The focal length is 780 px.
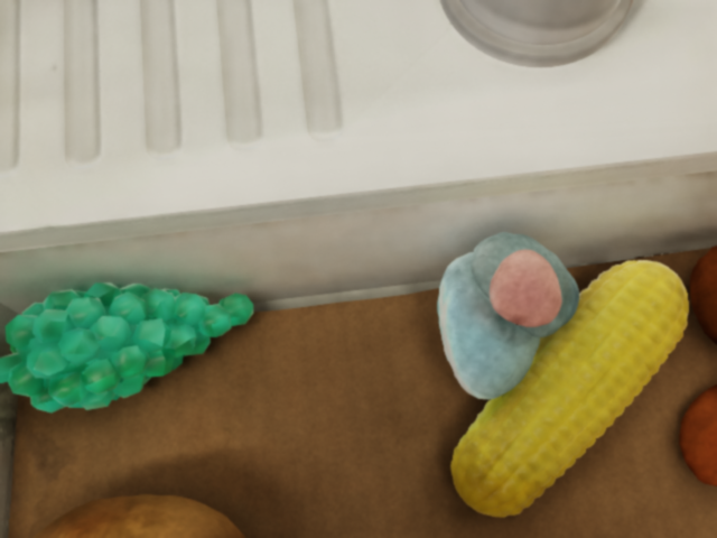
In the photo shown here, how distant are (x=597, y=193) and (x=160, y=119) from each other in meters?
0.121

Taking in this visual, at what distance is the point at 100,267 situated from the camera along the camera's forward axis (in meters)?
0.230

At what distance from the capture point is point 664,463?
243 mm

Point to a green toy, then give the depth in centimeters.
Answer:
(81,360), 22.3 centimeters

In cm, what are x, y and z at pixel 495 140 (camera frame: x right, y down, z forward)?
(3.1, -2.9, 17.5)

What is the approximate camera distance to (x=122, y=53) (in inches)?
7.17

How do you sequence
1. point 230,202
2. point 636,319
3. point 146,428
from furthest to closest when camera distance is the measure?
point 146,428 → point 636,319 → point 230,202

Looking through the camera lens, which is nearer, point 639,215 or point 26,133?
point 26,133

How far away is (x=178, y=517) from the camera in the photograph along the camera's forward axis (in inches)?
7.70

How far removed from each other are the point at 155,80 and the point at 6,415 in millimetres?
128

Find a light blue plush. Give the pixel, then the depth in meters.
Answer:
(485, 337), 0.220 meters

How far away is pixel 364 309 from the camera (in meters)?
0.269

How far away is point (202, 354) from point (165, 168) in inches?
3.91

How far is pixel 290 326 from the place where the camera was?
268 mm

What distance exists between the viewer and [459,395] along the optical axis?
255mm

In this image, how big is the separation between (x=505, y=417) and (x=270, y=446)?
0.077 m

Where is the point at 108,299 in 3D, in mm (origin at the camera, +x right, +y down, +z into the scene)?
(-76, 9, 236)

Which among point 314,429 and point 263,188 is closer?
point 263,188

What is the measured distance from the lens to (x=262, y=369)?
0.855 feet
